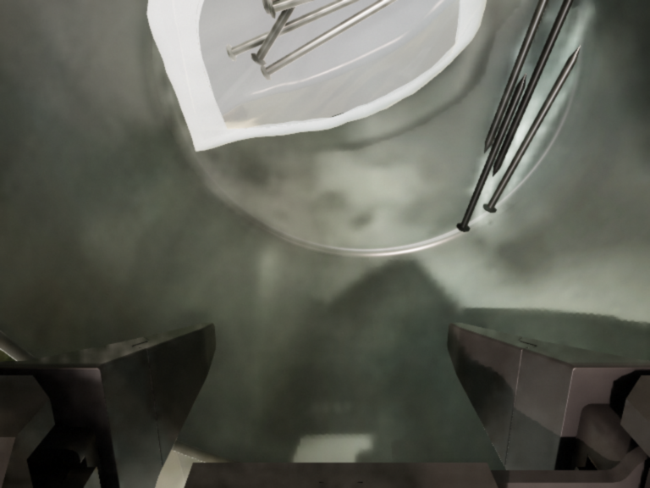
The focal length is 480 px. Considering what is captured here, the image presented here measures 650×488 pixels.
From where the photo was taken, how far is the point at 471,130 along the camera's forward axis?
19.9 centimetres

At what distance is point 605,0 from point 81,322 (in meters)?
0.212

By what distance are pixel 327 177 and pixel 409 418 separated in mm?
111

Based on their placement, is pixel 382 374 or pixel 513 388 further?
pixel 382 374

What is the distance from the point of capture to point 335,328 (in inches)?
8.99

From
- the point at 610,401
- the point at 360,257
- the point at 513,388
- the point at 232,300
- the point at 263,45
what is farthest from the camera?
the point at 360,257

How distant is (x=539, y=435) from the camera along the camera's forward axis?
11.5 centimetres

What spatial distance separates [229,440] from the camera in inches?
7.50

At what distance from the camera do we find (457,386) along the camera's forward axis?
20.4 centimetres

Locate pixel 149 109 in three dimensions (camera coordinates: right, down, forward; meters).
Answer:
(-0.072, -0.055, 0.196)

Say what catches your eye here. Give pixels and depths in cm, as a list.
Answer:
- loose nail [504, 128]: 19.3 cm

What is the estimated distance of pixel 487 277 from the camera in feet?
0.715

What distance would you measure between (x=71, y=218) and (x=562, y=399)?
0.165 meters

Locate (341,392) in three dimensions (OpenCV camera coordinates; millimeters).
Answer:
(7, 66, 212)

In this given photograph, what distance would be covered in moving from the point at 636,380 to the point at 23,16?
0.600 feet

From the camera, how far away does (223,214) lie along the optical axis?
0.752 ft

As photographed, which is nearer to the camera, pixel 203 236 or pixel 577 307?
pixel 577 307

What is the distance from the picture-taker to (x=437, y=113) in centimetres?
19.6
